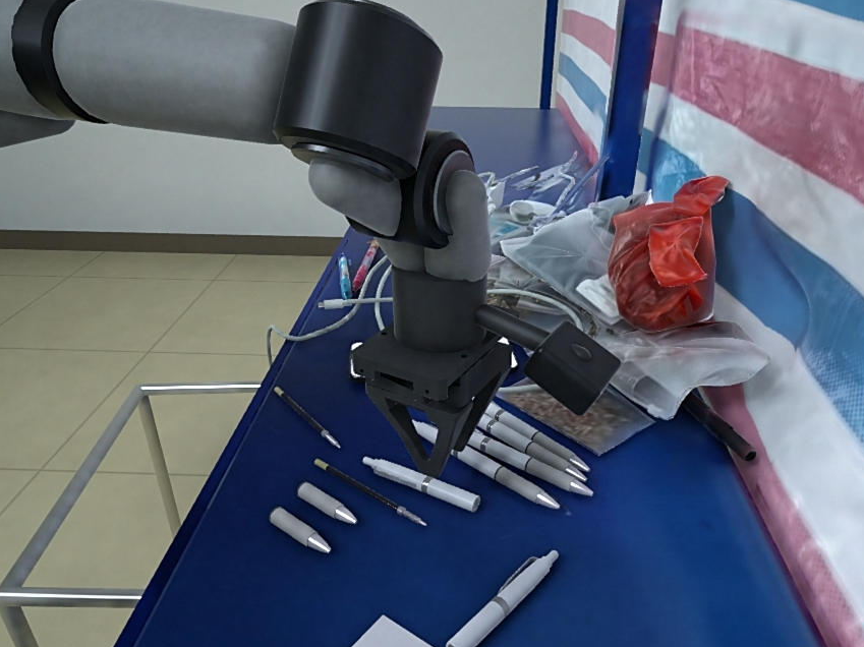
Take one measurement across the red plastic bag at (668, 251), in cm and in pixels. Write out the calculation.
Actual size ≈ 10.2 cm
Edges: (611, 244), (715, 257)
Size in the image = √((715 - 611)² + (257 - 244)²) = 105 px
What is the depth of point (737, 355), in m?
0.539
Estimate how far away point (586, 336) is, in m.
0.377
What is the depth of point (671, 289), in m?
0.580
